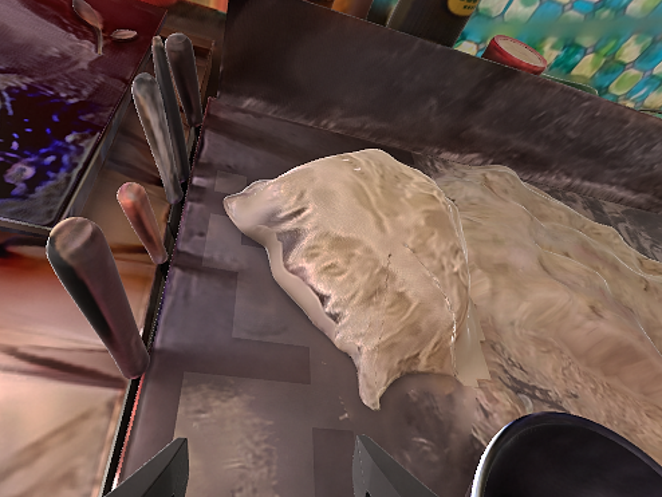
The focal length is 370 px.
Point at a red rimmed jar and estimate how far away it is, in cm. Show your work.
Position in the image: (524, 58)
Endpoints: (487, 44), (546, 64)
Apparent size = sqrt((546 - 487)**2 + (64 - 44)**2) = 62 px
Actual size ~ 7.3 cm
Distance from the camera = focal length * actual size / apparent size = 370 * 7.3 / 62 = 43.6 cm
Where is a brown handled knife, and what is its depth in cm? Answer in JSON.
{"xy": [87, 272], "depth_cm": 19.0}
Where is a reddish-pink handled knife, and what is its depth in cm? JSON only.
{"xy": [142, 213], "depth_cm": 25.6}
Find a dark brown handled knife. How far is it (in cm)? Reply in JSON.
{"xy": [185, 63], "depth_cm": 35.0}
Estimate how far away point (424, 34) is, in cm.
39.8
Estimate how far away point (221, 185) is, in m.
0.379
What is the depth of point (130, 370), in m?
0.248
